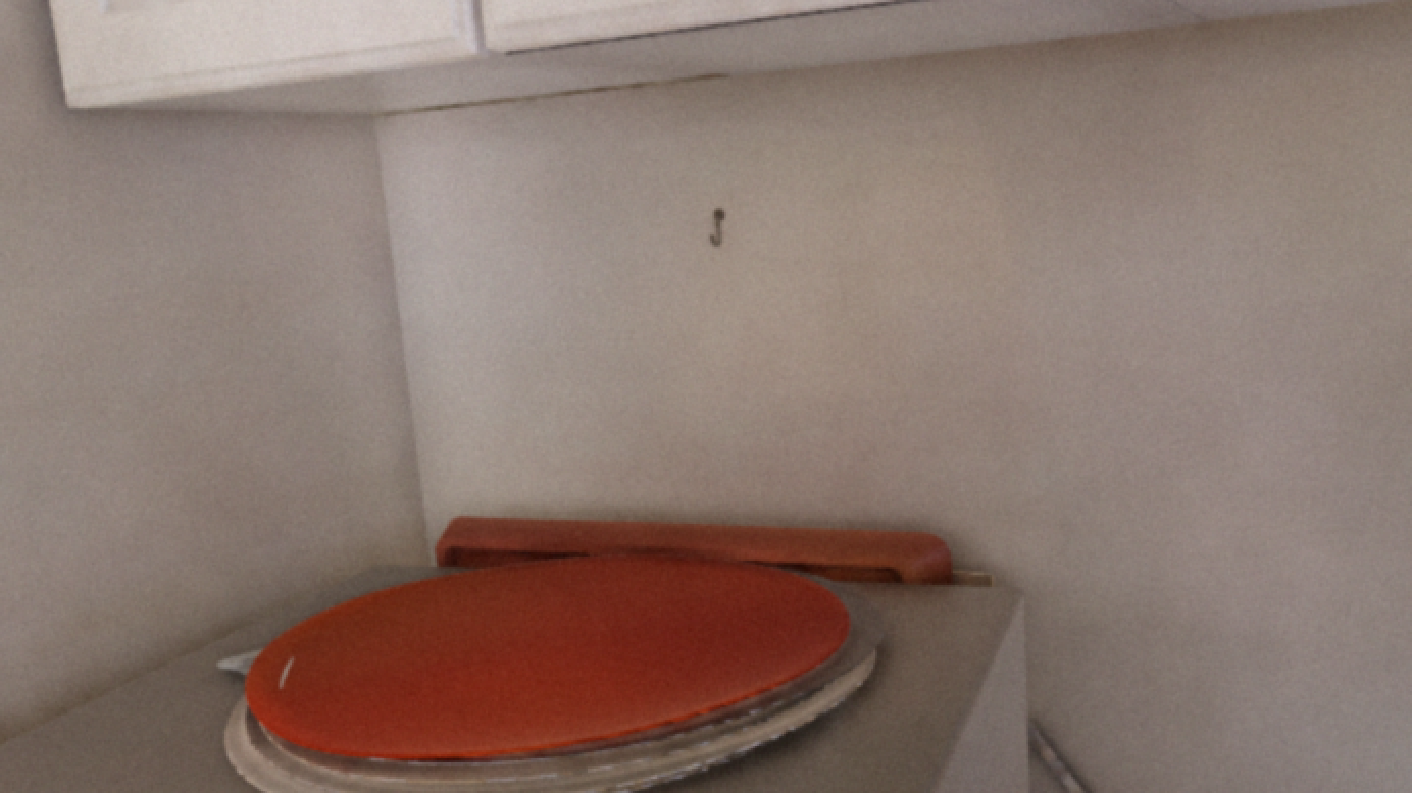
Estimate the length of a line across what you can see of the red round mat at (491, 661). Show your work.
Actual size: about 37.4 cm
Opposite edges: (246, 697), (846, 611)
Size in the image = sqrt((846 - 246)^2 + (697 - 611)^2) = 606 px
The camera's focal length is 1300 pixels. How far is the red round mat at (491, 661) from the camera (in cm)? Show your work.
Depth = focal length * actual size / size in the image = 1300 * 37.4 / 606 = 80.2 cm
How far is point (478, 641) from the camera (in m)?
0.859
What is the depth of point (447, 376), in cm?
117.3
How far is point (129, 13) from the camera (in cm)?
81.2
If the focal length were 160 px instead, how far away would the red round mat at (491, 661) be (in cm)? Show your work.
Depth = focal length * actual size / size in the image = 160 * 37.4 / 606 = 9.9 cm
